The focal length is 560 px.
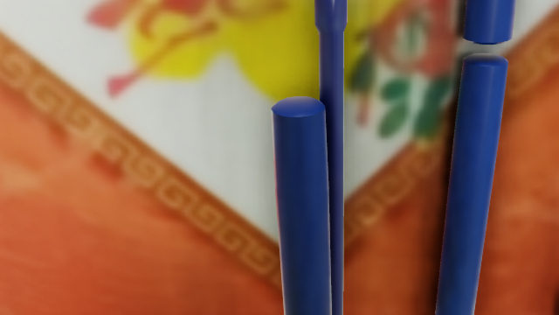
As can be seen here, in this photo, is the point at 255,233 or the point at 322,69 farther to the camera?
the point at 255,233

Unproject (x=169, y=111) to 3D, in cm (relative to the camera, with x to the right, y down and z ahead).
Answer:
(-1.9, -0.8, 9.3)

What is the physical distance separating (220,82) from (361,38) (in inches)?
0.93

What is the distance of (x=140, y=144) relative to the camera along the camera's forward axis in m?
0.096

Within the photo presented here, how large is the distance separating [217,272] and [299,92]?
3.9cm

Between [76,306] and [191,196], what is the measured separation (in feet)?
0.118

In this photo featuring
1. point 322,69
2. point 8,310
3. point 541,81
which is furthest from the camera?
point 8,310

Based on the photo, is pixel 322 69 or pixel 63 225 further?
pixel 63 225

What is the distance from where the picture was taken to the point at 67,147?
0.318 ft

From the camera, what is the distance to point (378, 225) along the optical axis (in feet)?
0.331

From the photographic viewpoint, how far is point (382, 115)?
0.302 ft

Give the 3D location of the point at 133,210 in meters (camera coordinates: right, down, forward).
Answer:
(-0.027, 0.010, 0.102)

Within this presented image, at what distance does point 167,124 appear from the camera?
0.094 m

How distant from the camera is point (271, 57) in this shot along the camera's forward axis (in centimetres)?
8.9

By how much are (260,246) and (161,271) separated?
20mm

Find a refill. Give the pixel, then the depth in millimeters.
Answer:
[326, 26], 64 millimeters

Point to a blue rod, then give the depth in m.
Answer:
(464, 192), 0.090 m

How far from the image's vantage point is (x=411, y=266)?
10.4cm

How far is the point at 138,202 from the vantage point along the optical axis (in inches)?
3.98
